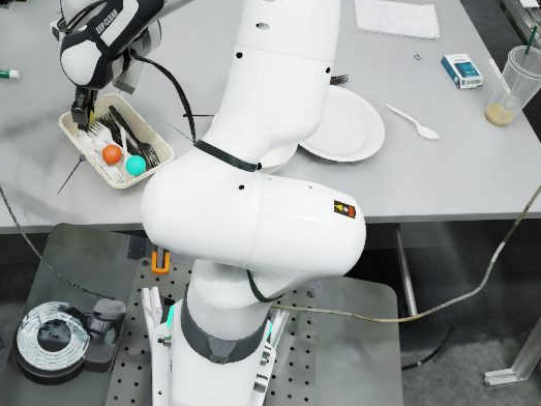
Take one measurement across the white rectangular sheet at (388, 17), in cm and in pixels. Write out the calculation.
True span ~ 22.0 cm
Endpoints: (356, 14), (438, 22)
Apparent span = sqrt((438 - 356)**2 + (22 - 14)**2) = 82 px
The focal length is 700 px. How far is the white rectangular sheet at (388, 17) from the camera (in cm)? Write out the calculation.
Depth = focal length * true span / apparent span = 700 * 22.0 / 82 = 187.8 cm
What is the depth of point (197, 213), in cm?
74.8
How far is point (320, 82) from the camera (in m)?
0.737
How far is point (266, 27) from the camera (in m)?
0.726
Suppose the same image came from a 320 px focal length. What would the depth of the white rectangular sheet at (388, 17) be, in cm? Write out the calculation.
Depth = focal length * true span / apparent span = 320 * 22.0 / 82 = 85.9 cm
